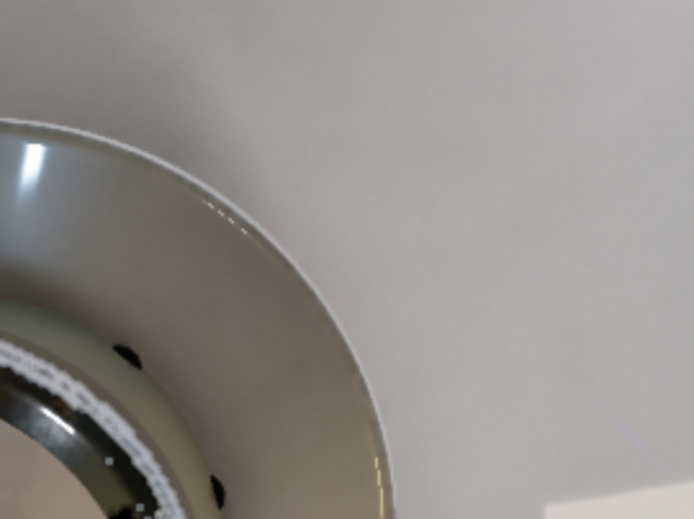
How much distance separates the camera from pixel 320,371?
Options: 274 millimetres | 158 millimetres
158 millimetres
Depth to pixel 104,276, please.
Options: 156 millimetres | 285 millimetres
156 millimetres
Determine the distance from pixel 183,191 to pixel 104,276.
10 millimetres
Could you estimate how far pixel 307,348 is from the camera?
Options: 86 millimetres | 158 millimetres | 46 millimetres
158 millimetres
How far off is pixel 230,391 from whoever took this picture?
Options: 50 millimetres | 156 millimetres | 276 millimetres | 88 millimetres
156 millimetres
Along the viewing direction, how far away is pixel 296,376?
Options: 298 millimetres | 158 millimetres
158 millimetres
